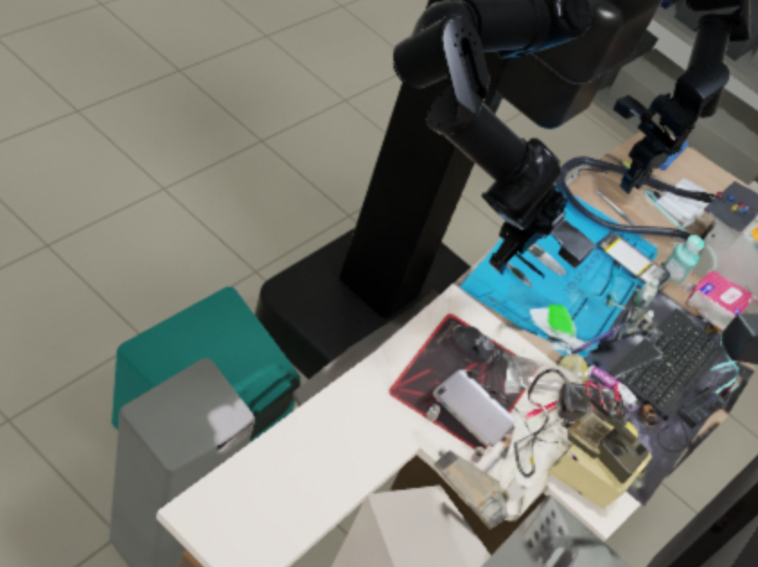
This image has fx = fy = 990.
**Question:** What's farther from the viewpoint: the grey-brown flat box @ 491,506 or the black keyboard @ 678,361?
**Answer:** black keyboard

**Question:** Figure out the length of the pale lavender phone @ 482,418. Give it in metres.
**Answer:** 0.14

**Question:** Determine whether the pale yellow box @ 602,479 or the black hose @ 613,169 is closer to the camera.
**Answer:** pale yellow box

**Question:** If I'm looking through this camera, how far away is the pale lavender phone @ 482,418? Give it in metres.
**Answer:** 1.78

